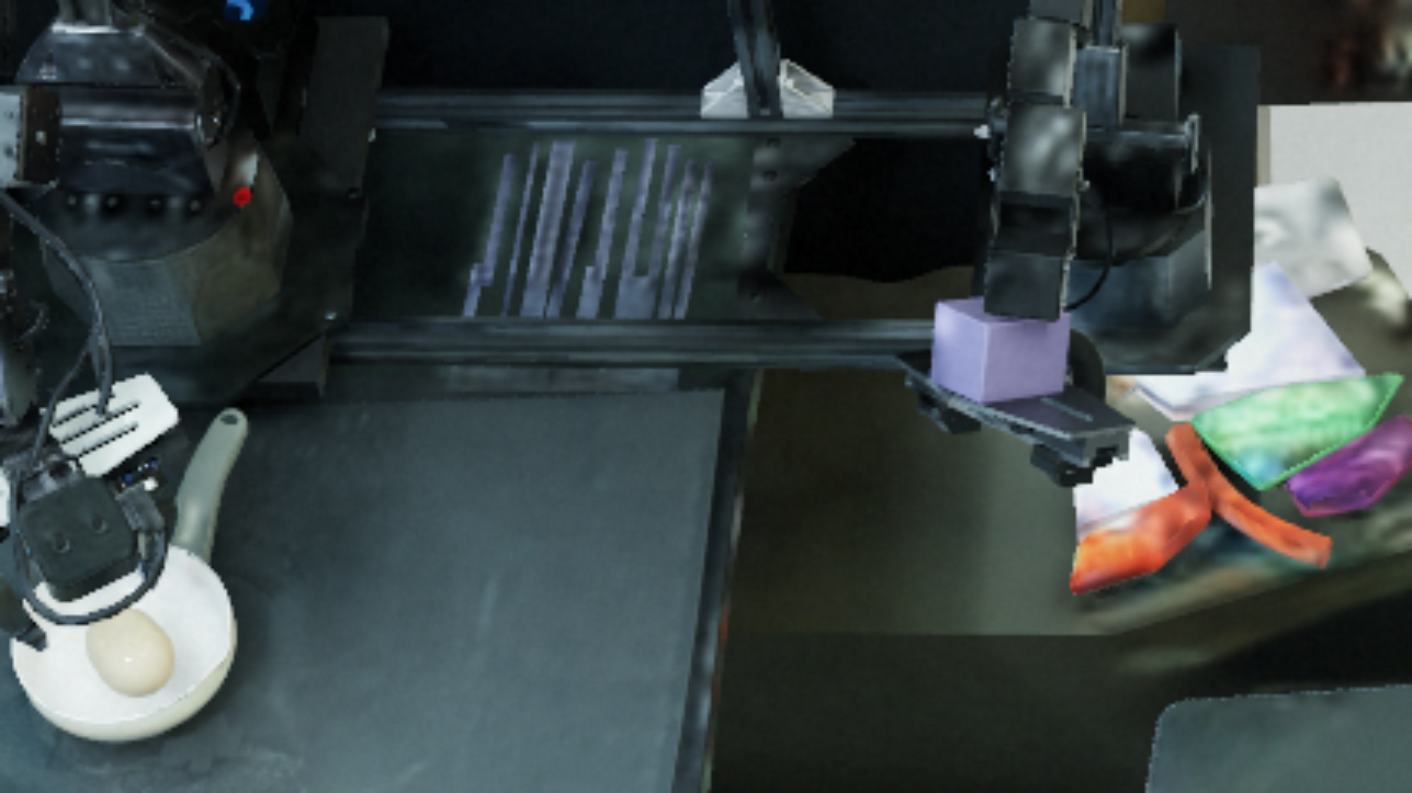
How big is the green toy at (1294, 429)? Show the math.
Real size ≈ 11.2 cm
Edges: (1217, 455), (1392, 397)
Size in pixels = sqrt((1392 - 1217)^2 + (455 - 397)^2) = 184 px
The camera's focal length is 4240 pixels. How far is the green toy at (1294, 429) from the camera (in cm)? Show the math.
Depth = focal length * real size / size in pixels = 4240 * 11.2 / 184 = 258.1 cm
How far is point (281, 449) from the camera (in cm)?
230.8
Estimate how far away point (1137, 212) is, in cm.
225.2
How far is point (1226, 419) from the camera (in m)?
2.50
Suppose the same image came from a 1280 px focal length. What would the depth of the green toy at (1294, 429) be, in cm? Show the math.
Depth = focal length * real size / size in pixels = 1280 * 11.2 / 184 = 77.9 cm
